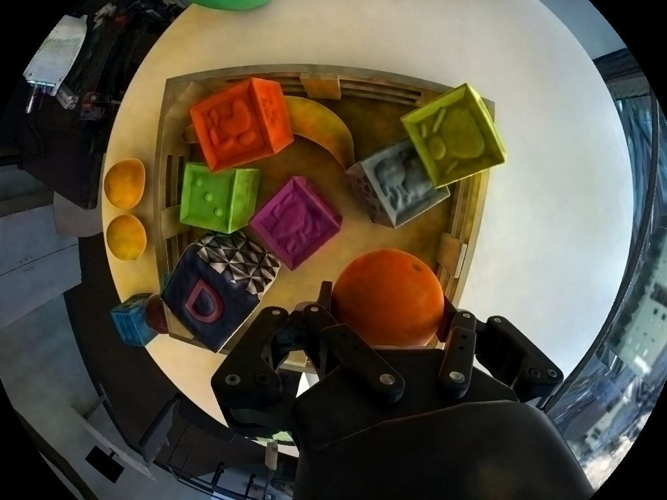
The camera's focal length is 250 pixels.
(1) Estimate the real-world distance between the orange red cube @ (223, 138) and the purple cube @ (281, 228).
A. 14.6 centimetres
B. 8.1 centimetres
C. 26.5 centimetres
D. 4.4 centimetres
Solution: B
(2) Give the depth of the green cube @ (230, 196) relative to the camera.
A. 18.2 centimetres
B. 9.4 centimetres
C. 4.8 centimetres
D. 35.4 centimetres
Solution: A
(3) I want to know how far the yellow cube @ (443, 136) is from the camera.
A. 13.3 centimetres
B. 9.4 centimetres
C. 18.8 centimetres
Solution: A
